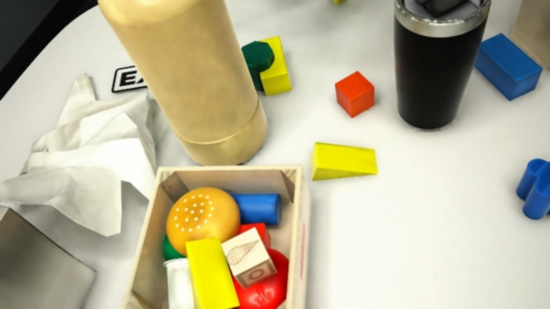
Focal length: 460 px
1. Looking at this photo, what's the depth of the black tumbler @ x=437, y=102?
Roughly 16.4 inches.
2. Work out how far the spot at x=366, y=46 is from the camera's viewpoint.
Looks like 21.3 inches.
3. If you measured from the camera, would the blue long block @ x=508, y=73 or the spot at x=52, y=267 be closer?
The spot at x=52, y=267 is the nearer one.
